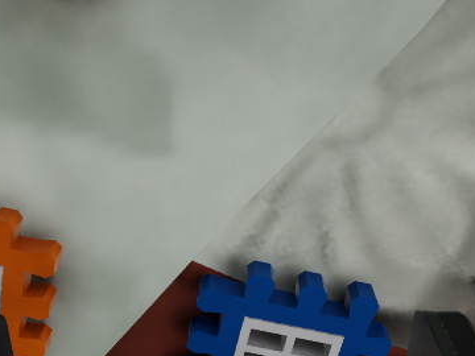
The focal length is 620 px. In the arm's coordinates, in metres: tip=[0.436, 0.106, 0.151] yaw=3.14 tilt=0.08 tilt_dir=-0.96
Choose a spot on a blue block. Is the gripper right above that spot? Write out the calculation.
Blue block: pixel (309, 355)
Where the gripper would land: (224, 186)
Error right in the image: about 0.021 m
Error up in the image: about -0.042 m
Image right, in the arm's axes = (cos(yaw), sin(yaw)) = (cos(3.14), sin(3.14)) = (-1.000, 0.002)
Image up, in the arm's axes = (-sin(yaw), cos(yaw)) = (-0.002, -1.000)
Move = error right * image right + error up * image up = 0.021 * (-1.000, 0.002) + (-0.042) * (-0.002, -1.000) = (-0.021, 0.042) m
Target = tip + move = (0.436, 0.106) + (-0.021, 0.042) = (0.415, 0.148) m
Distance to move = sqrt((-0.021)^2 + 0.042^2) = 0.047 m
Lined up (within 0.02 m)? 0.047 >= 0.02, so no
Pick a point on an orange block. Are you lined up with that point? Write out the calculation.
Orange block: pixel (9, 292)
Where the gripper would land: (224, 186)
Error right in the image: about -0.051 m
Error up in the image: about -0.026 m
Image right, in the arm's axes = (cos(yaw), sin(yaw)) = (cos(3.14), sin(3.14)) = (-1.000, 0.002)
Image up, in the arm's axes = (-sin(yaw), cos(yaw)) = (-0.002, -1.000)
Move = error right * image right + error up * image up = -0.051 * (-1.000, 0.002) + (-0.026) * (-0.002, -1.000) = (0.051, 0.026) m
Target = tip + move = (0.436, 0.106) + (0.051, 0.026) = (0.487, 0.132) m
Distance to move = sqrt(0.051^2 + 0.026^2) = 0.057 m
Lined up (within 0.02 m)? 0.057 >= 0.02, so no
